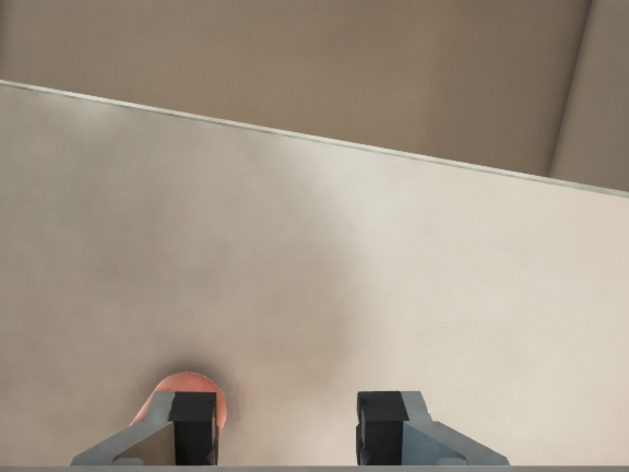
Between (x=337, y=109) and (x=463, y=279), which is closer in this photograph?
(x=463, y=279)

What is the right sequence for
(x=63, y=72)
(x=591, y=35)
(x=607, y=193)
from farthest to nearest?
(x=63, y=72) > (x=591, y=35) > (x=607, y=193)

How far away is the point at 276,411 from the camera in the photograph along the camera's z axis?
303mm

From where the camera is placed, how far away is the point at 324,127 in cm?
56.7

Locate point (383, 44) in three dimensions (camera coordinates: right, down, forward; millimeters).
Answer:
(48, -132, 557)

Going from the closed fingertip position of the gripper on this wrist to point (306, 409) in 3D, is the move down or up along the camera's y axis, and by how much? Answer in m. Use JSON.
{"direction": "down", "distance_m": 0.022}

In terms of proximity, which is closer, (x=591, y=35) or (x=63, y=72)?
(x=591, y=35)

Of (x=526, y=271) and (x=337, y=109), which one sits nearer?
(x=526, y=271)

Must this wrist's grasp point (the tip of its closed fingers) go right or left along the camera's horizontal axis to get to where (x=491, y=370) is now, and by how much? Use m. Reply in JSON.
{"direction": "right", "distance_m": 0.071}

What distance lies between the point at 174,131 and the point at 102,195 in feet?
0.118

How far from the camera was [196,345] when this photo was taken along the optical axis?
0.300 m

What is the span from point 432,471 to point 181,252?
0.572ft

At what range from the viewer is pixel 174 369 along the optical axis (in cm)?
30.2

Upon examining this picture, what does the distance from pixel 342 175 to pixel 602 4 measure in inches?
12.41

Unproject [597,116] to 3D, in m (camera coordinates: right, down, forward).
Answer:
(0.166, -0.070, 0.482)

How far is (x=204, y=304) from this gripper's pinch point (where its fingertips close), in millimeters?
112

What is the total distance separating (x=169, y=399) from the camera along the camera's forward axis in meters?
0.180

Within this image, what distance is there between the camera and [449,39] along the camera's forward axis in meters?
0.554

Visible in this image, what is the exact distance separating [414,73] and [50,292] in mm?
336

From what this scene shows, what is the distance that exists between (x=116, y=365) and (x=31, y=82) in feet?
1.111

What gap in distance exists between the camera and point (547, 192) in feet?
0.935

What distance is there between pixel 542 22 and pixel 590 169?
12.8 cm

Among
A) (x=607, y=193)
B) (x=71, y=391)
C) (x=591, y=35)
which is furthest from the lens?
(x=591, y=35)

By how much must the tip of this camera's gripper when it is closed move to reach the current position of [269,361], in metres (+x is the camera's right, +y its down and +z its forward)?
(-0.010, 0.004, 0.107)

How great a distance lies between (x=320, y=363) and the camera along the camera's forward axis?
0.299 m

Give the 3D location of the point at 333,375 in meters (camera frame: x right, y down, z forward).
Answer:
(0.007, 0.052, 0.299)

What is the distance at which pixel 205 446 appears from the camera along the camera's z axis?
17.3 cm
